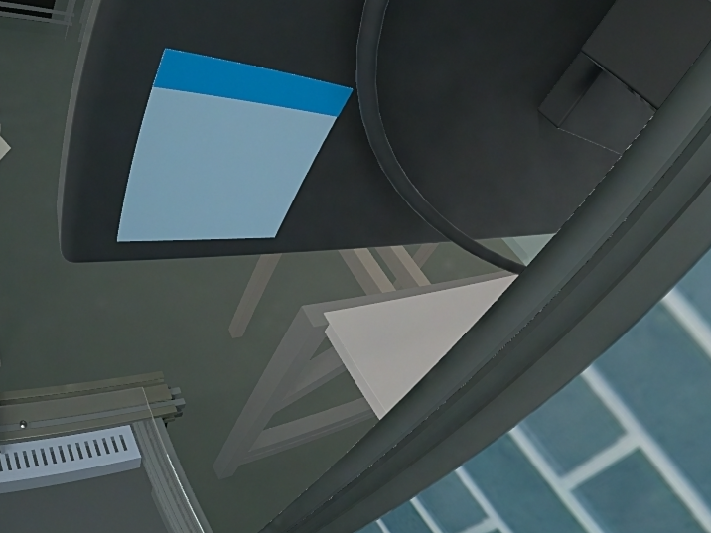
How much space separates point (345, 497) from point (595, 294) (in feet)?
0.66

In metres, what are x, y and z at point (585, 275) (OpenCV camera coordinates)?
(0.077, 0.004, 0.143)

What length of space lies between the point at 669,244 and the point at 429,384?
11.0cm

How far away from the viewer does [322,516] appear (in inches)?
11.25

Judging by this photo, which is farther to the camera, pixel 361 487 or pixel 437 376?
pixel 361 487

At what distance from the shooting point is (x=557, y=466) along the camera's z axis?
15.6 cm

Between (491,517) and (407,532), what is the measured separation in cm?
6.4

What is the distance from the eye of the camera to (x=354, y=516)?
0.780ft

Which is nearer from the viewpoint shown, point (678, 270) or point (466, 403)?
point (678, 270)

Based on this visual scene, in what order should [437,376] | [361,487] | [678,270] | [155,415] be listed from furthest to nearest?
[155,415] > [361,487] > [437,376] > [678,270]

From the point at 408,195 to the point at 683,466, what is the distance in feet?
0.43

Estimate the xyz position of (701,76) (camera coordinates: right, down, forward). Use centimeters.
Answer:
(9.7, -5.2, 9.6)

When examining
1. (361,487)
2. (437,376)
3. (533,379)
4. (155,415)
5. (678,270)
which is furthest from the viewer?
(155,415)

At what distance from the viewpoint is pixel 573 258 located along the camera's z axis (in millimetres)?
134

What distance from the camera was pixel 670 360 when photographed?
4.77 inches

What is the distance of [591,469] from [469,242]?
99mm

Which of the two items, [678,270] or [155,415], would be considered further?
[155,415]

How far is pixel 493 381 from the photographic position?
176 mm

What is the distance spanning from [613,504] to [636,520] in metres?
0.01

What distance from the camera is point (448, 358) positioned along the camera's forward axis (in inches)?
6.97

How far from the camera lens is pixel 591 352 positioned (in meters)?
0.13

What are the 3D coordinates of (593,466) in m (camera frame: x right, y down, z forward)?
(0.084, 0.077, 0.145)

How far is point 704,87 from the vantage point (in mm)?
96
